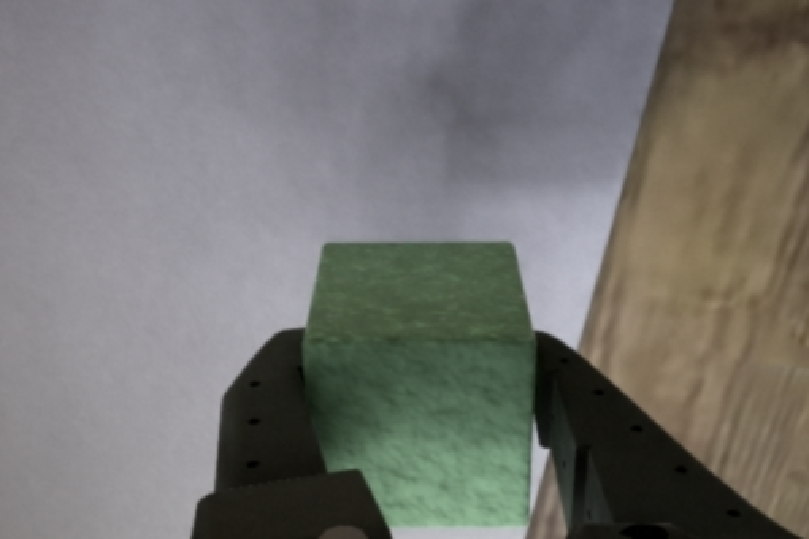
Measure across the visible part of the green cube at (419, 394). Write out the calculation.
Physical size ≈ 4.5 cm
Opposite edges: (419, 242), (419, 527)
Size in pixels = 527 - 242 = 285 px
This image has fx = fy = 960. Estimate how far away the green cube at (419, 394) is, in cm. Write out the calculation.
Depth = focal length × physical size / size in pixels = 960 × 4.5 / 285 = 15.2 cm
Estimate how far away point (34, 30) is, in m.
0.200
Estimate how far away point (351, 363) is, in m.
0.138
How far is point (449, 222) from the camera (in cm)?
21.4
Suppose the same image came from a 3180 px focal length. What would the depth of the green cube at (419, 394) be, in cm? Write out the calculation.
Depth = focal length × physical size / size in pixels = 3180 × 4.5 / 285 = 50.2 cm
